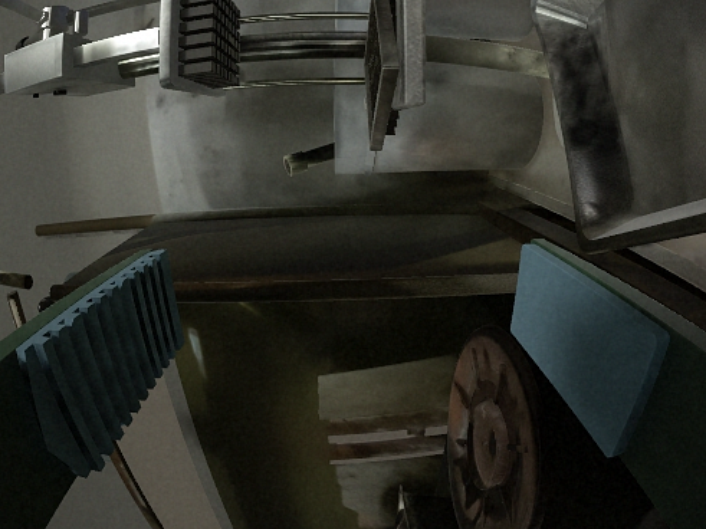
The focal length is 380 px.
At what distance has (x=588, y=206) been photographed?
256 millimetres

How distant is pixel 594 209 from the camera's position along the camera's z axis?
0.836ft

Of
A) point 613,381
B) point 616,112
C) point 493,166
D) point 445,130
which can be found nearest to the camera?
point 613,381

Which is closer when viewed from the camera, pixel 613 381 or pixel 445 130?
pixel 613 381

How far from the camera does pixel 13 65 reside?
18.7 centimetres

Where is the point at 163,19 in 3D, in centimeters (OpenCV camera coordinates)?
(-11.4, -14.7, 17.6)

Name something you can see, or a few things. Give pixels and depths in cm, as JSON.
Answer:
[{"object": "burner ring", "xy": [489, 522], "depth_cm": 33.8}, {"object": "metal cutter press", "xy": [210, 55], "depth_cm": 19.5}]

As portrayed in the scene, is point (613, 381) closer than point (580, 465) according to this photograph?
Yes

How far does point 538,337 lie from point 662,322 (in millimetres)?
34

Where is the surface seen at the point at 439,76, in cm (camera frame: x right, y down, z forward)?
(9.2, -20.1, 36.7)

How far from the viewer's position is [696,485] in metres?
0.028

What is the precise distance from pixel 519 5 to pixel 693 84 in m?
0.256

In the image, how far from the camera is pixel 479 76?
373mm

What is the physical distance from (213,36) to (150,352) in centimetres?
20.4

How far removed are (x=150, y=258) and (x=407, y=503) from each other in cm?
51.7

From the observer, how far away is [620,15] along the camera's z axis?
0.696 feet

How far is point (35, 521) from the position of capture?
0.031 meters

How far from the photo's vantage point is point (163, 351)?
75mm
